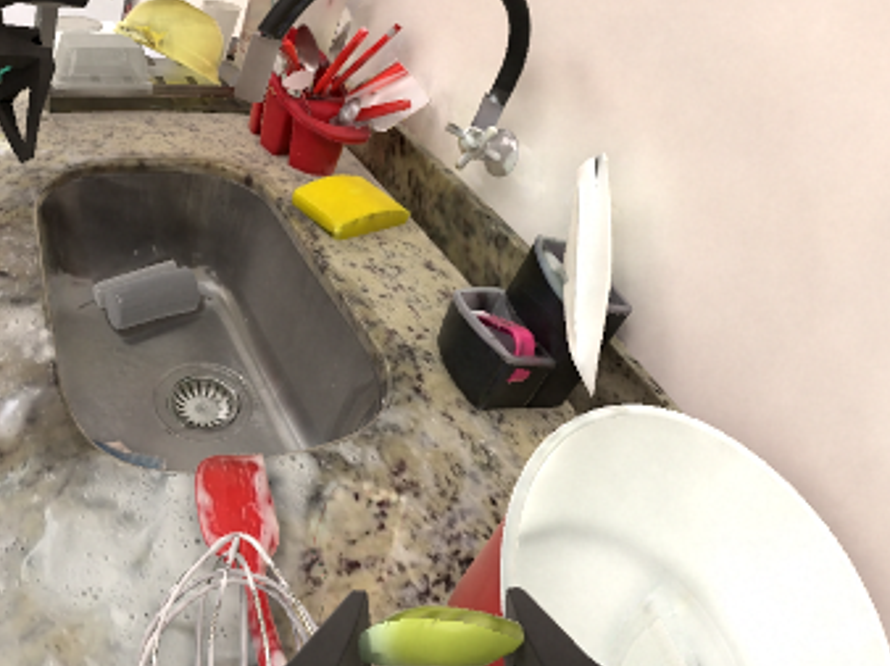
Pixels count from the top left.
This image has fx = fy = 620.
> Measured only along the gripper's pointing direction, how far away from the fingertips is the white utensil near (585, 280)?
38 cm.
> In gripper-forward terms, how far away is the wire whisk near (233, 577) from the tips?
12 cm.
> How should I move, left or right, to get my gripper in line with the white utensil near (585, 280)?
Right.
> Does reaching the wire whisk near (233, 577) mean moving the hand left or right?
Left.
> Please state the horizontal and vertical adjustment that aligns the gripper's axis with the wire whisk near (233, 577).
Left 9 cm, then down 10 cm.
